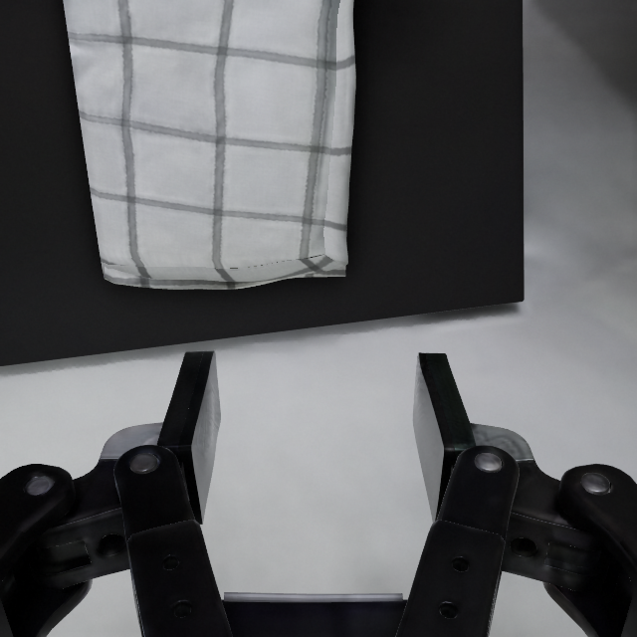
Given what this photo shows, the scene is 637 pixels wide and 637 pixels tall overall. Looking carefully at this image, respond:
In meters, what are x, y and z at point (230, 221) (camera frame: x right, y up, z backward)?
(-0.036, 0.040, -0.309)

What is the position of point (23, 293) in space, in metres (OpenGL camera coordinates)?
(-0.137, 0.012, -0.349)

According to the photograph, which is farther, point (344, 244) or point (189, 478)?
point (344, 244)

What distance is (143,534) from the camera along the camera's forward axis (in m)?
0.121

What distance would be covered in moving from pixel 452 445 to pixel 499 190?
0.191 metres

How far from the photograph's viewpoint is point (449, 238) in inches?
13.00

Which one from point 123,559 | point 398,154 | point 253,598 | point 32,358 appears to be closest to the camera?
point 253,598

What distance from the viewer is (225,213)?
30.7 centimetres

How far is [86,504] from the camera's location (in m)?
0.140

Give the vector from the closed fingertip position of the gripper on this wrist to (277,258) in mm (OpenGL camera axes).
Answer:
(-17, 41, -130)

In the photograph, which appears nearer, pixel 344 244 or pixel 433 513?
pixel 433 513

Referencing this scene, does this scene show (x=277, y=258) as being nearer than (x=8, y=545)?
No

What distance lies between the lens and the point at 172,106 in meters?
0.285

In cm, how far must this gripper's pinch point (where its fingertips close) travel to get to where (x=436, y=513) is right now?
4.8

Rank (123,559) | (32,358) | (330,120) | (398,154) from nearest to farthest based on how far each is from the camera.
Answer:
(123,559), (330,120), (398,154), (32,358)

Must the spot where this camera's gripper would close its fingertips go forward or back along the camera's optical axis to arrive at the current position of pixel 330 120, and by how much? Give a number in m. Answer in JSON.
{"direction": "forward", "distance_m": 0.096}

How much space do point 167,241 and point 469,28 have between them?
0.480ft

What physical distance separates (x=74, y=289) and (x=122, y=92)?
0.339 ft

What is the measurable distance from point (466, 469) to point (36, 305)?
0.268 metres

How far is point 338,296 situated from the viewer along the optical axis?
0.348 metres

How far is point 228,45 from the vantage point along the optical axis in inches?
10.66

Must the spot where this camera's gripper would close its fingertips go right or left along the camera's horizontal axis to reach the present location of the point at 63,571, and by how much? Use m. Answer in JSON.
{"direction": "left", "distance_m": 0.047}

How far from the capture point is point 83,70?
0.924 feet

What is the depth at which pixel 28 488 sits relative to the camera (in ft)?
0.447

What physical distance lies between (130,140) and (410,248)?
126 millimetres

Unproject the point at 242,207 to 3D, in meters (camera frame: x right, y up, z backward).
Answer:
(-0.031, 0.045, -0.305)

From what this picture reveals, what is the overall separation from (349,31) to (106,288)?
160mm
